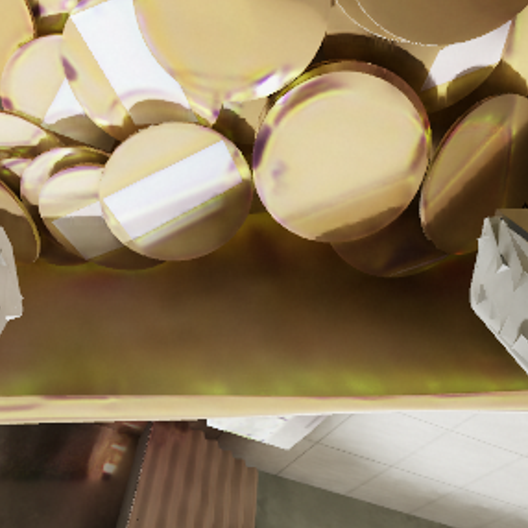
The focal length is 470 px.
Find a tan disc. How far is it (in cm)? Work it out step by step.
Pixel: (357, 137)
Opposite edges: (253, 156), (426, 156)
Size in the image = 426 - 253 = 173 px
True size ≈ 5.6 cm
Distance from the camera = focal length × true size / size in the image = 470 × 5.6 / 173 = 15.2 cm
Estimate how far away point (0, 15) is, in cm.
16.0
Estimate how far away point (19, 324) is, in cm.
19.7
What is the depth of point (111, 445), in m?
1.749
